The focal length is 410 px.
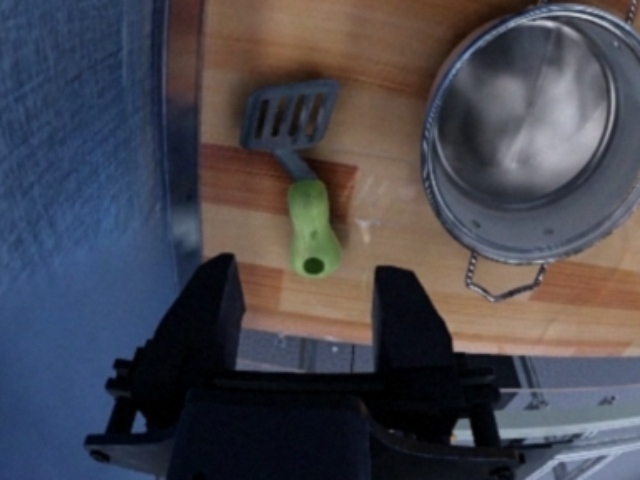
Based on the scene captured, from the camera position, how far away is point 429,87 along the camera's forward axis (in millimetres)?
137

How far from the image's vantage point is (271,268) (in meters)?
0.195

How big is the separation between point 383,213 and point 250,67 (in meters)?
0.082

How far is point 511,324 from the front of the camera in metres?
0.213

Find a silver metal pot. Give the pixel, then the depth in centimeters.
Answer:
[566, 87], 12.9 centimeters

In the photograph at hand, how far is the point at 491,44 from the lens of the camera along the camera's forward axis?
0.404 ft

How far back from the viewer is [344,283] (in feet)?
0.651

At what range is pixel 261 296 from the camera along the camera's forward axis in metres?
0.208

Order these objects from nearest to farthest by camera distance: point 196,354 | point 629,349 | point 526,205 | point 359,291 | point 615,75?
point 196,354, point 615,75, point 526,205, point 359,291, point 629,349

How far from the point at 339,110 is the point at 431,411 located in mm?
110

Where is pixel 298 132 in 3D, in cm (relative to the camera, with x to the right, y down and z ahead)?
(-0.8, -3.9, 14.4)

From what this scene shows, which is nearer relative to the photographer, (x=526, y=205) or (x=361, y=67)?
(x=361, y=67)

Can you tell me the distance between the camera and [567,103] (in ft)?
0.435

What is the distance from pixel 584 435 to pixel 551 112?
0.421 m

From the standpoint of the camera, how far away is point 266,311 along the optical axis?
21.5 cm

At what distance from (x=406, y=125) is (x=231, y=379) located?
0.357ft

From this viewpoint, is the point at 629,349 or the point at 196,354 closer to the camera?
the point at 196,354

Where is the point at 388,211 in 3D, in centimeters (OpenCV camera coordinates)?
(2.9, -1.2, 17.2)
